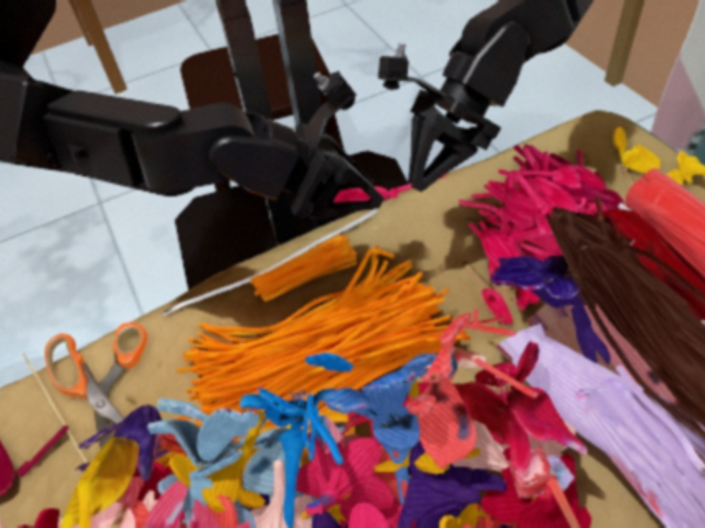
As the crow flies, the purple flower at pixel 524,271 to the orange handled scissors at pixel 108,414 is five hundred nine millimetres.
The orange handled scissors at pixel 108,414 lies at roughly seven hundred eighty-six millimetres from the camera.
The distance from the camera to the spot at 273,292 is eight hundred seventy-eight millimetres.
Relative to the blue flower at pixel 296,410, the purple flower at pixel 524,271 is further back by ninety-two millimetres.
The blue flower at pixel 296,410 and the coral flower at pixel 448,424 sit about one hundred forty-four millimetres from each other.
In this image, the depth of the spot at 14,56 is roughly seven hundred sixty-eight millimetres.
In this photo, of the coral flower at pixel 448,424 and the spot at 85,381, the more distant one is the spot at 85,381.
